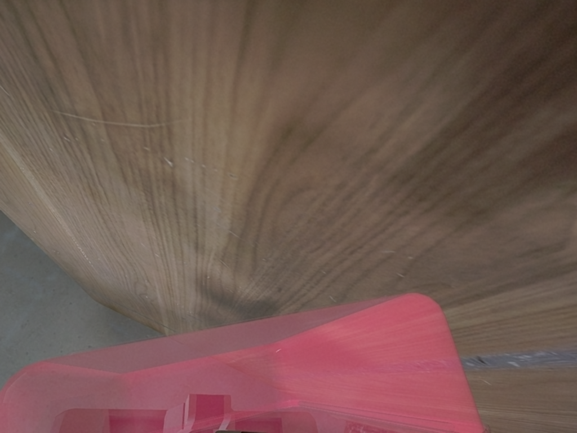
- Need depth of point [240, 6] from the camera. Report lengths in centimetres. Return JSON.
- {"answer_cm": 10.8}
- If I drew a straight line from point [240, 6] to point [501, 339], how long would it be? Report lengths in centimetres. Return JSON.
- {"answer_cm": 21.2}
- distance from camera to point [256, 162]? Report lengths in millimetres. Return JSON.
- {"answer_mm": 171}
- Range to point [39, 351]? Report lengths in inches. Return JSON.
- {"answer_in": 40.7}
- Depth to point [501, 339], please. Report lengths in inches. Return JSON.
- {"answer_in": 8.8}
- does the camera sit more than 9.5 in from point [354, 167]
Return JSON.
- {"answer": false}
